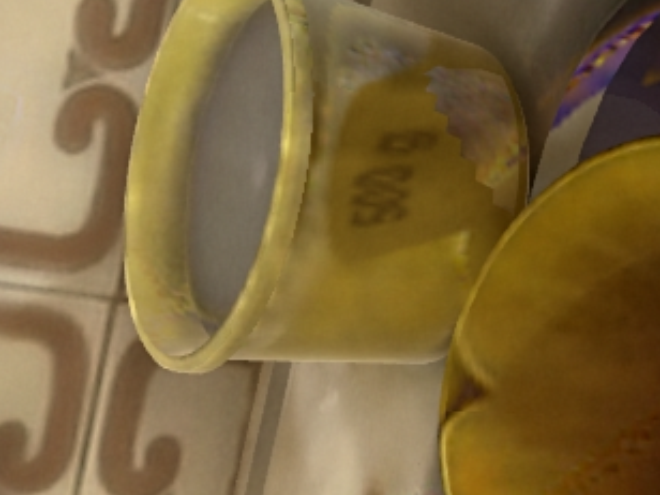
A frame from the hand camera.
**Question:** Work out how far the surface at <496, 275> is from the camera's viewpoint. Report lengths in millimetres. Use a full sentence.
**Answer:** The camera sees the surface at <496, 275> at a depth of 383 millimetres.

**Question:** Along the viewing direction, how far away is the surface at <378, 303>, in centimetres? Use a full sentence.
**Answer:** The distance between the lens and the surface at <378, 303> is 39.5 centimetres.

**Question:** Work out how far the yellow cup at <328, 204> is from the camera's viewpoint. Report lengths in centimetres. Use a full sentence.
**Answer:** Looking through the camera, the yellow cup at <328, 204> is about 37.3 centimetres away.

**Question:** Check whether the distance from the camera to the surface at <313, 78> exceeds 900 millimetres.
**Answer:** no

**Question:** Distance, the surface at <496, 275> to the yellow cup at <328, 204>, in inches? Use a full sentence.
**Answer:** A string stretched from the surface at <496, 275> to the yellow cup at <328, 204> would measure 1.9 inches.

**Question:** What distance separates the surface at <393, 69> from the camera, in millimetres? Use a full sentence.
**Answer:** In camera coordinates, the surface at <393, 69> has a depth of 391 millimetres.

